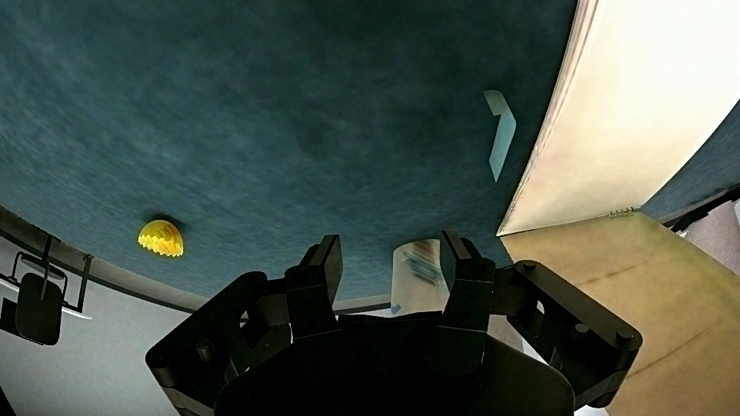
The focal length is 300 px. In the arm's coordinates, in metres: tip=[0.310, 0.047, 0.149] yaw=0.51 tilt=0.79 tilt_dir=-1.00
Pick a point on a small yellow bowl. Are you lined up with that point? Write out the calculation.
Small yellow bowl: pixel (162, 231)
Where the gripper would land, going straight down: (380, 152)
Error right in the picture ≈ -0.198 m
Error up in the picture ≈ -0.049 m
Picture right, in the arm's axes = (cos(yaw), sin(yaw)) = (cos(0.51), sin(0.51)) = (0.873, 0.488)
Picture up, in the arm's axes = (-sin(yaw), cos(yaw)) = (-0.488, 0.873)
Move = error right × picture right + error up × picture up = -0.198 × (0.873, 0.488) + (-0.049) × (-0.488, 0.873) = (-0.149, -0.139) m
New position = tip + move = (0.310, 0.047) + (-0.149, -0.139) = (0.161, -0.092) m
Distance to move = √((-0.149)² + (-0.139)²) = 0.204 m
Lined up (within 0.02 m)? 0.204 ≥ 0.02, so no
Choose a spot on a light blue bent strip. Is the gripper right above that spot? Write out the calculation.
Light blue bent strip: pixel (509, 127)
Where the gripper would land, going straight down: (380, 152)
Error right in the picture ≈ 0.071 m
Error up in the picture ≈ 0.030 m
Picture right, in the arm's axes = (cos(yaw), sin(yaw)) = (cos(0.51), sin(0.51)) = (0.873, 0.488)
Picture up, in the arm's axes = (-sin(yaw), cos(yaw)) = (-0.488, 0.873)
Move = error right × picture right + error up × picture up = 0.071 × (0.873, 0.488) + 0.030 × (-0.488, 0.873) = (0.047, 0.061) m
New position = tip + move = (0.310, 0.047) + (0.047, 0.061) = (0.357, 0.108) m
Distance to move = √(0.047² + 0.061²) = 0.077 m
Lined up (within 0.02 m)? 0.077 ≥ 0.02, so no
